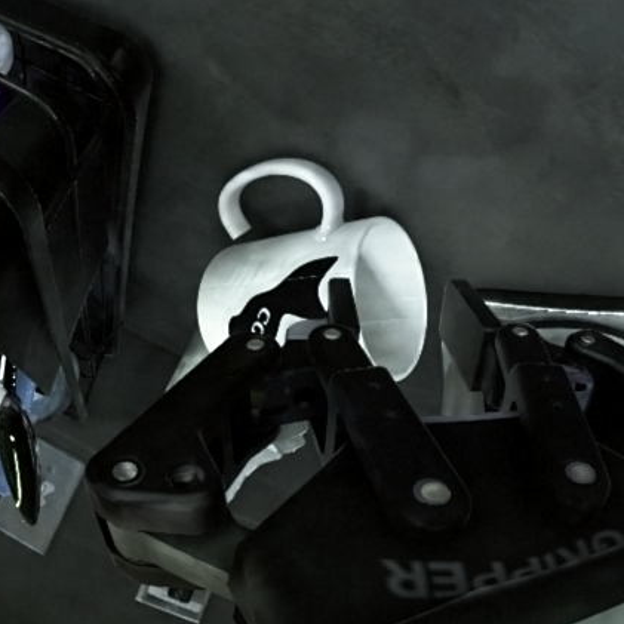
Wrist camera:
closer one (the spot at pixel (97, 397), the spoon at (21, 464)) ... the spoon at (21, 464)
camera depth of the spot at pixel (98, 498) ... 2.8 in
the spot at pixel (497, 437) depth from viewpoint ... 3.5 in
